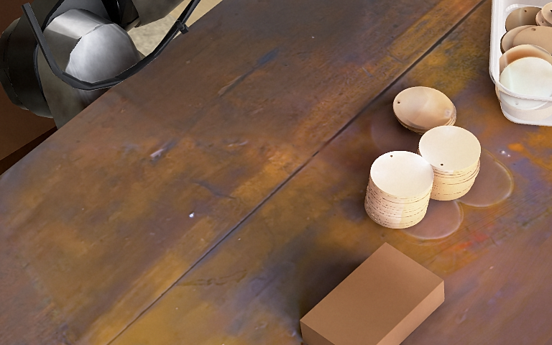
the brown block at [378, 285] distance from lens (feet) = 4.4
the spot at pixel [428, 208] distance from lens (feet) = 4.7
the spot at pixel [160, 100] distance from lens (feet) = 5.0
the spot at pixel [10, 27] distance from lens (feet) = 5.4
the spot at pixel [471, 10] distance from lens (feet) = 5.3
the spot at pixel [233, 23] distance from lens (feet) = 5.2
